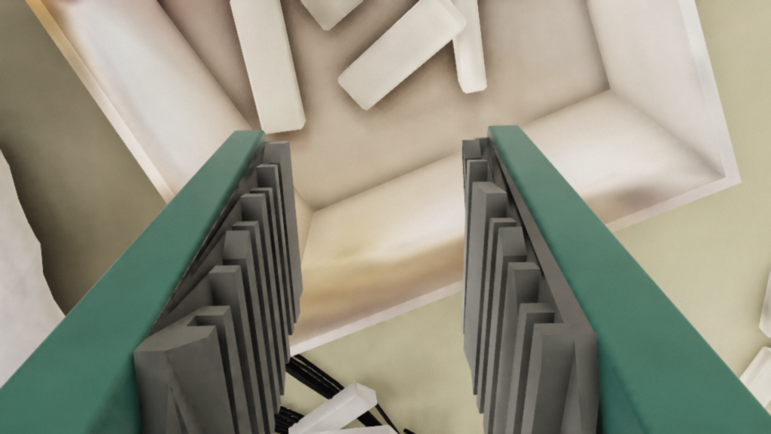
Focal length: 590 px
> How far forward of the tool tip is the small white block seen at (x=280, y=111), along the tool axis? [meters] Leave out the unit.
0.067
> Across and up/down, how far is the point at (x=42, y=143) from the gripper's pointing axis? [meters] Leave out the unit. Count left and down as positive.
(+0.090, +0.016)
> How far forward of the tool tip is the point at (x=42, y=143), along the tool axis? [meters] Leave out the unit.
0.076
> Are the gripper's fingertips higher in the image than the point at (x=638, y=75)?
nope
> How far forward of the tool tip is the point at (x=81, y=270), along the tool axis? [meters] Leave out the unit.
0.076
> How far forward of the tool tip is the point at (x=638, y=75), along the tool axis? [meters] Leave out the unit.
0.049
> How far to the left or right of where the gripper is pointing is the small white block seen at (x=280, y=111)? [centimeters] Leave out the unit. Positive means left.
+2.4
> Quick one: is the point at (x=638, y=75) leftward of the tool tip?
nope
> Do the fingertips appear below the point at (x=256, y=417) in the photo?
nope
